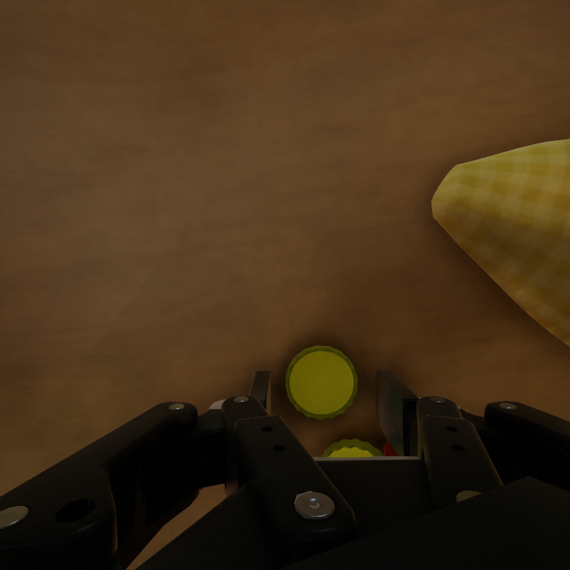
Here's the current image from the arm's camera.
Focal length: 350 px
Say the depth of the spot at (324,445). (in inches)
6.3 inches, roughly.
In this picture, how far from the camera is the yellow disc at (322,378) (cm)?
It's roughly 15.4 centimeters from the lens.
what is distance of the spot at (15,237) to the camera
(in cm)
Approximately 16.1 centimeters.
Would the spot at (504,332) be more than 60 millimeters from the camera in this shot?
yes
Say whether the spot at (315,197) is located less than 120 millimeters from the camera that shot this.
no
